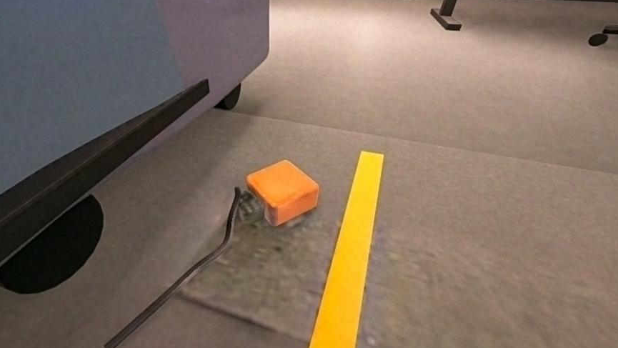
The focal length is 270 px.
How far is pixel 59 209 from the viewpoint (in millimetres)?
205

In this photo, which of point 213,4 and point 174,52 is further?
point 213,4

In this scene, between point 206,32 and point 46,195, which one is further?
point 206,32

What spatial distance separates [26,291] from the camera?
25.3 cm

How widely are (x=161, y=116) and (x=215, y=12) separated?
187mm

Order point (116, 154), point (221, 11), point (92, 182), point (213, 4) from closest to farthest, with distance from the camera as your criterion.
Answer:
1. point (92, 182)
2. point (116, 154)
3. point (213, 4)
4. point (221, 11)

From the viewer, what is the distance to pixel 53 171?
206mm

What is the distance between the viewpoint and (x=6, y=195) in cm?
18.0

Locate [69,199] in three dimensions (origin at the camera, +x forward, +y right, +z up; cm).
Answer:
(21.2, -21.7, -2.3)

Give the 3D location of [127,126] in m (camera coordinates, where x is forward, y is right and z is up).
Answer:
(0.268, -0.207, 0.053)

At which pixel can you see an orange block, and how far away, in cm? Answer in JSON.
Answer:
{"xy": [272, 184], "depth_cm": 41.5}

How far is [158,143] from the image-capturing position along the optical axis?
1.108 feet

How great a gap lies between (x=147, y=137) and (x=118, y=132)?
0.036 metres

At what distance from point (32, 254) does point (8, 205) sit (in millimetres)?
116

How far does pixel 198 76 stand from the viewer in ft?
1.228

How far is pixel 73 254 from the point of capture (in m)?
0.299

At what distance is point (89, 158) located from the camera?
224mm

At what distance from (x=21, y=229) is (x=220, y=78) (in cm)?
33.4
